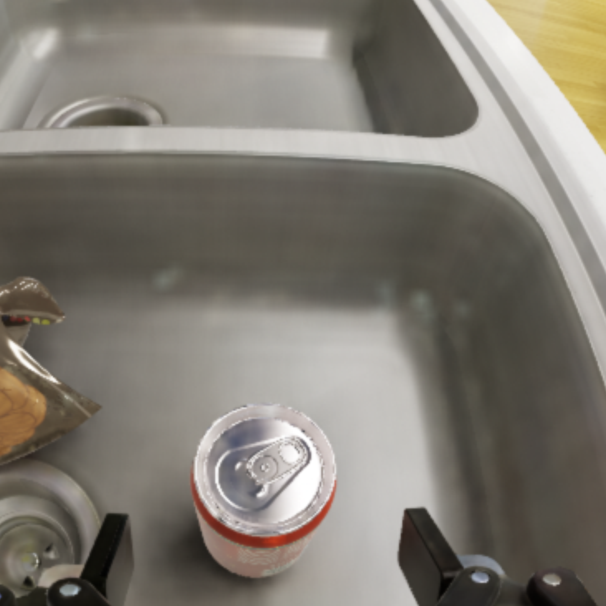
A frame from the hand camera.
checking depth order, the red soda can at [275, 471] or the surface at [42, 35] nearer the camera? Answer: The red soda can at [275, 471]
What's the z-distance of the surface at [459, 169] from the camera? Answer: 29.4 cm
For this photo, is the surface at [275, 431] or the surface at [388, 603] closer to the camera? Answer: The surface at [275, 431]
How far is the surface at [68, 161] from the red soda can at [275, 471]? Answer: 19.2 cm
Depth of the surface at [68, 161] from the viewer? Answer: 26.8 cm
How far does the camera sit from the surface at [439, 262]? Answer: 34.4 cm
